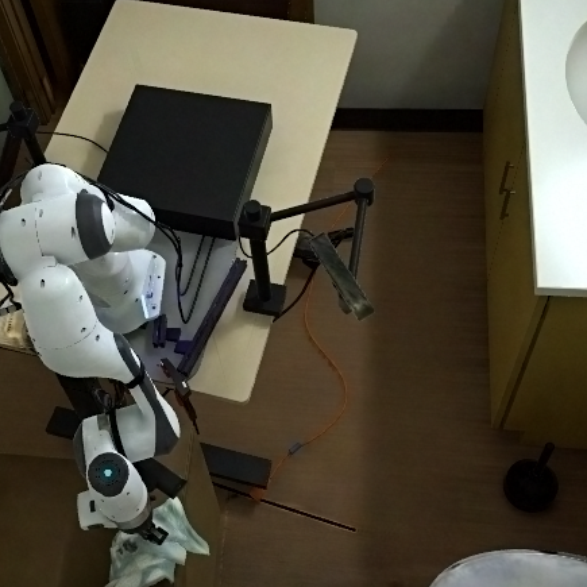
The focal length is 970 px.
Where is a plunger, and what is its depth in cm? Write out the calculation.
Position in the image: (522, 490)
Opposite edges: (527, 458), (533, 512)
Apparent size = √((533 − 527)² + (512 − 458)²) = 54 px
Physical size ≈ 14.0 cm
Depth = focal length × physical size ÷ apparent size = 970 × 14.0 ÷ 54 = 251.5 cm
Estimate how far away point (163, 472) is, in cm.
176.4
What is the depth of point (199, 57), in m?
2.58
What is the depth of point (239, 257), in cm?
224.7
